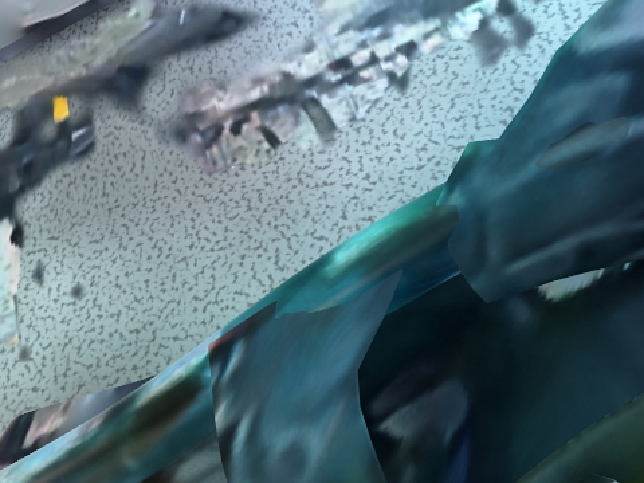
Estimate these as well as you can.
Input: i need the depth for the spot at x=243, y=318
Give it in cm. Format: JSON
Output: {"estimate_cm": 16.4}
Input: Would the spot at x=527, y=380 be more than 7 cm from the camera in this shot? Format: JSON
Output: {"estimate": true}
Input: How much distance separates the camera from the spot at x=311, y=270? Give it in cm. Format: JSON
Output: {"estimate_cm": 16.3}
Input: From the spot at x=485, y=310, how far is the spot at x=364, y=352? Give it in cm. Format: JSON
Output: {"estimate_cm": 4.5}
